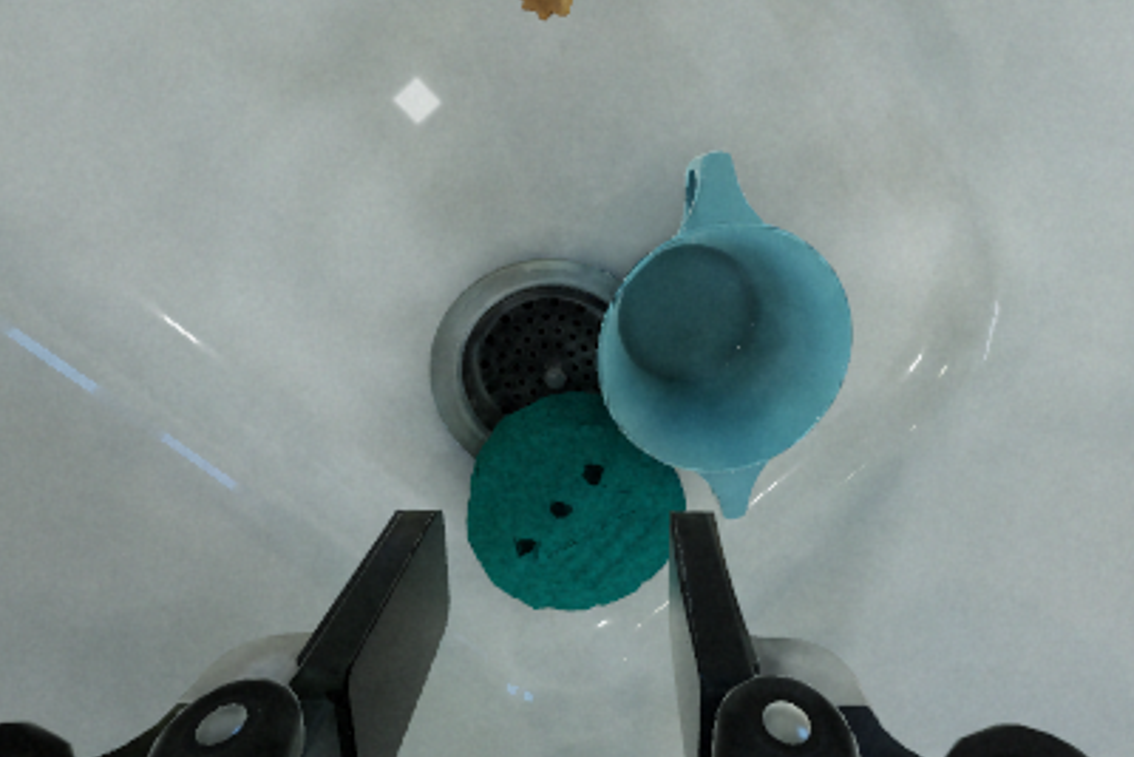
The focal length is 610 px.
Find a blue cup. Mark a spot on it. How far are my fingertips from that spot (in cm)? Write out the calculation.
Where the fingertips would meet: at (555, 557), depth ≈ 10.5 cm
Blue cup: at (747, 318), depth ≈ 28.6 cm
Forward = object depth - fingertip depth = 28.6 - 10.5 = 18.1 cm
Right of the fingertips ≈ 7.1 cm
Down from the fingertips ≈ -4.9 cm
Total distance = sqrt(forward^2 + right^2 + down^2) = sqrt(18.1^2 + 7.1^2 + (-4.9)^2) = 20.1 cm
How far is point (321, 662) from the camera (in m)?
0.068
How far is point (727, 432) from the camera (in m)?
0.258
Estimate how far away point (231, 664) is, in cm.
7.1
